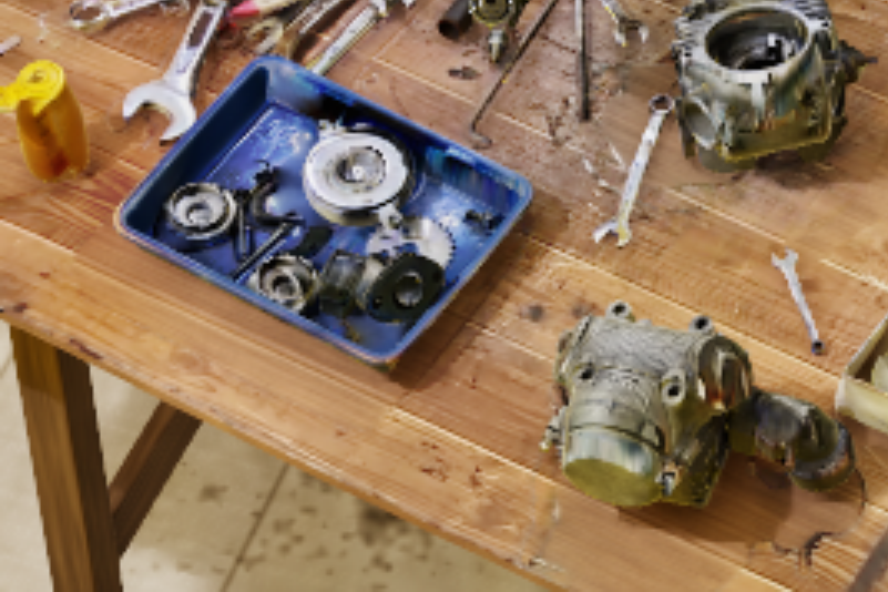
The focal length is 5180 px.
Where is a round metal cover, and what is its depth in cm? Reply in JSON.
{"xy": [357, 181], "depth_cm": 417.6}
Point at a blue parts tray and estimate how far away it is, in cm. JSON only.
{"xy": [261, 98], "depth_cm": 426.1}
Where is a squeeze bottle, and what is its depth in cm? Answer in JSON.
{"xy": [51, 98], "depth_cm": 414.4}
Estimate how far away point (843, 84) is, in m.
4.21
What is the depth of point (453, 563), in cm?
484.4
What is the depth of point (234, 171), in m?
4.22
